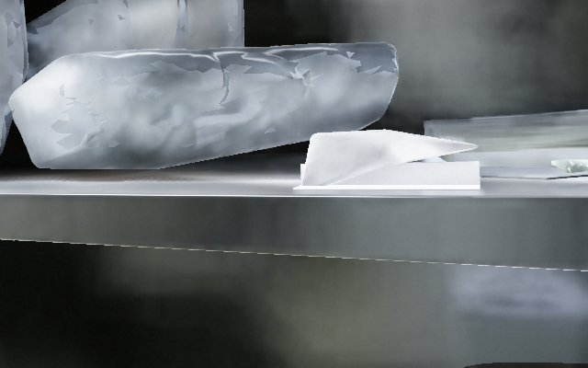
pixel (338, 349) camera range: 53.8 cm
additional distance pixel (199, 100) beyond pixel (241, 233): 5.4 cm
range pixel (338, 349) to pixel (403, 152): 39.1 cm
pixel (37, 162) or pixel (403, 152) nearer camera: pixel (403, 152)
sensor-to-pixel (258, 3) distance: 51.8 cm
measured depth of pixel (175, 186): 25.6 cm
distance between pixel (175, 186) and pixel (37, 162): 14.2 cm
